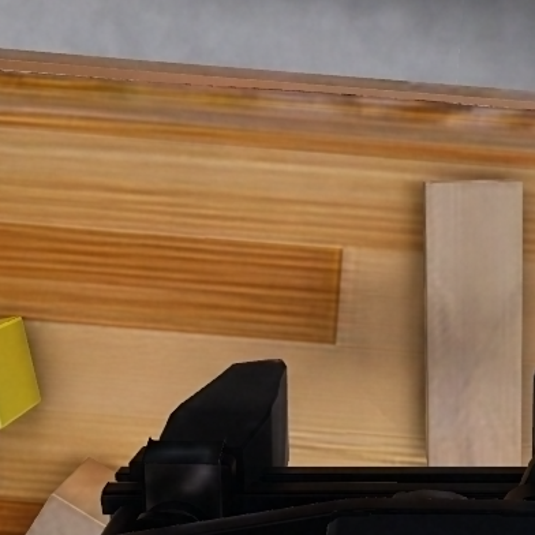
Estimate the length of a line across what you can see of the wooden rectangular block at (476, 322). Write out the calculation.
Actual size ≈ 3.0 cm
Edges: (424, 322), (522, 322)
Size in the image = 522 - 424 = 98 px
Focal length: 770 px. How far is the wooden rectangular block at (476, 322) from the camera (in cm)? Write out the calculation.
Distance from the camera = focal length * actual size / size in the image = 770 * 3.0 / 98 = 23.6 cm
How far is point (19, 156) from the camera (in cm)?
24.3
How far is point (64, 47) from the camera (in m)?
0.766
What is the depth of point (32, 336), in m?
0.250
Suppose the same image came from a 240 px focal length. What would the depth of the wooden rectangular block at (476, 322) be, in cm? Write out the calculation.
Distance from the camera = focal length * actual size / size in the image = 240 * 3.0 / 98 = 7.3 cm
